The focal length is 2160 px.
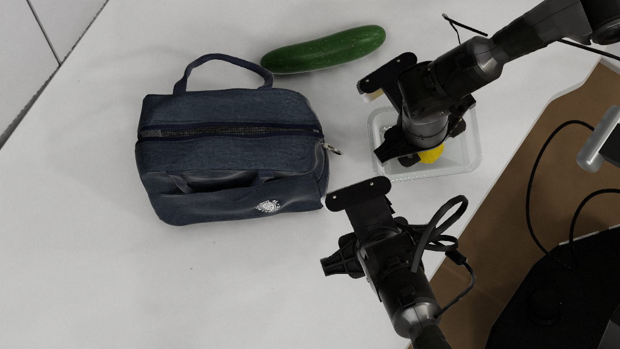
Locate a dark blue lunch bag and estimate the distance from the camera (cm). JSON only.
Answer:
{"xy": [231, 148], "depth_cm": 267.2}

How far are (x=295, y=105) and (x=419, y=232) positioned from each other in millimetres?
249

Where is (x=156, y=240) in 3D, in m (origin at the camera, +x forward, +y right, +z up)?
(2.843, -0.201, -0.086)

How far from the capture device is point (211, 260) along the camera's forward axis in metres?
2.83

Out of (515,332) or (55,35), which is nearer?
(55,35)

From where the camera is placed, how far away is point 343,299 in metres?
2.81

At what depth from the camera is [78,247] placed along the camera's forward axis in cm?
284.6

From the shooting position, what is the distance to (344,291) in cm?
281.2

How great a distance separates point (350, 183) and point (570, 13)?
490mm

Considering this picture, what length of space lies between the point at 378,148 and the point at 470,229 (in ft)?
2.88

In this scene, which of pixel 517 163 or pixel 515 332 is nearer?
pixel 515 332

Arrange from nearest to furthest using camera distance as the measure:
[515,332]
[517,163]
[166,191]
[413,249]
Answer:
[413,249]
[166,191]
[515,332]
[517,163]

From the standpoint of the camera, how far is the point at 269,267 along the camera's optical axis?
2826 mm

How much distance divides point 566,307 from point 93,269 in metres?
0.83

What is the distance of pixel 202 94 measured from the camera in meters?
2.69

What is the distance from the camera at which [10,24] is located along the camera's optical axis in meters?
2.67

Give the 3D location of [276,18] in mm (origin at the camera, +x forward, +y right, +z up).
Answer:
(2915, -45, 210)

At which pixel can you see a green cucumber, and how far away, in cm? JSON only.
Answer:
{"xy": [283, 61], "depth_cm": 286.2}

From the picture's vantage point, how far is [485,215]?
358.5 cm
